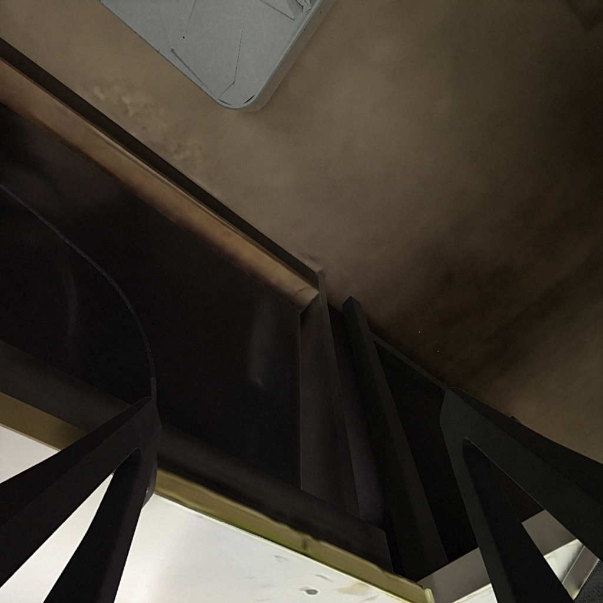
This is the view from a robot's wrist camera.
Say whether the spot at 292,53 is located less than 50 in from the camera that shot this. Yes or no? Yes.
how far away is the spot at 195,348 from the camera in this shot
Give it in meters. 0.494
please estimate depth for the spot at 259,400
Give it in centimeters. 50.6
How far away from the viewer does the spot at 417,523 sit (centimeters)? 43.8
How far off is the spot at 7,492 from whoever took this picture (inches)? 2.5
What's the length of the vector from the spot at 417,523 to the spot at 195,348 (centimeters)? 36.3
